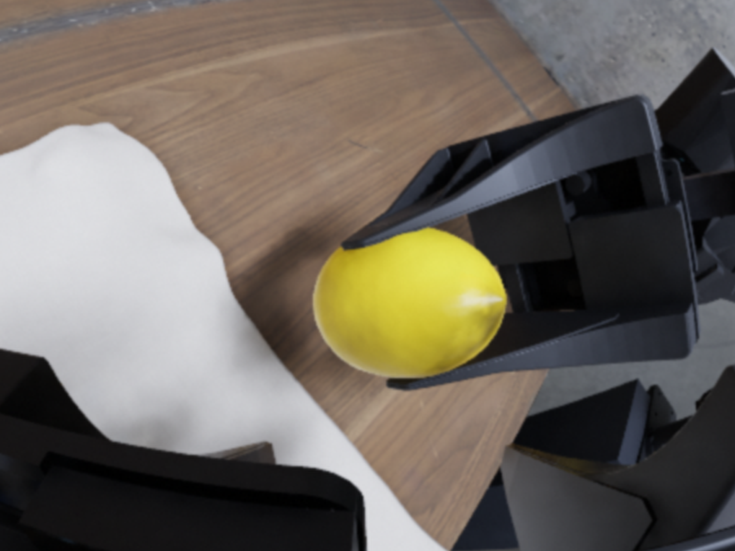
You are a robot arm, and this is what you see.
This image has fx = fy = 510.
Q: Can you tell me whether the spot at pixel [369, 248] or the spot at pixel [127, 59] is closer to the camera?
A: spot at pixel [369, 248]
Q: What distance is the yellow lemon at pixel [388, 297] from the camera at? In metres, please. Number only.
A: 0.17
Q: Please determine how far apart the yellow lemon at pixel [388, 297] and the spot at pixel [665, 201] are. In metres, please. Number only.
A: 0.12
Q: i need the depth for the spot at pixel [193, 264]
In metres, please. Number only.
A: 0.28
Q: The spot at pixel [665, 201] nearer to the lens than the spot at pixel [57, 145]?
A: yes
Q: Estimate depth: the spot at pixel [362, 251]. In metres, please. Number only.
A: 0.18
Q: How far from the camera would you say the spot at pixel [255, 405] is? In metres, please. Number only.
A: 0.28
